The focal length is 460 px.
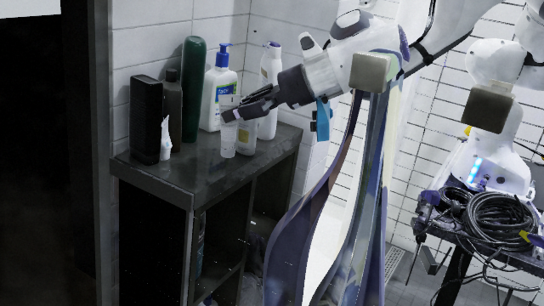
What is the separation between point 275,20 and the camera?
1.159m

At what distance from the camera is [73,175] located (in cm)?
182.5

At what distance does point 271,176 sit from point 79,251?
44.27 inches

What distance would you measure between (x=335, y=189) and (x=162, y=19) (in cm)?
174.1

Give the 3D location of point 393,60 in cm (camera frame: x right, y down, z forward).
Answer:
(16.3, -12.4, 62.2)

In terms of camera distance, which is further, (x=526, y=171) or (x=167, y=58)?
(x=526, y=171)

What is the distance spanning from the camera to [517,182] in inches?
48.81

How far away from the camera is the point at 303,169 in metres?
1.253

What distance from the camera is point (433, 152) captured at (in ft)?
7.142

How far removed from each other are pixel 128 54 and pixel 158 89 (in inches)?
3.70

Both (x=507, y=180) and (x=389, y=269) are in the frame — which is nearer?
(x=507, y=180)

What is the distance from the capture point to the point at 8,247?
2.094m

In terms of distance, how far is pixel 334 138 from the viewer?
2.415m

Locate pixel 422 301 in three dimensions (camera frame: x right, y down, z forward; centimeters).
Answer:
(66.6, 65.8, 206.1)

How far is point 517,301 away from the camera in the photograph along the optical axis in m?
2.156

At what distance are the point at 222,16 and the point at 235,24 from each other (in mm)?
59

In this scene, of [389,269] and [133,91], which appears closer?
[133,91]
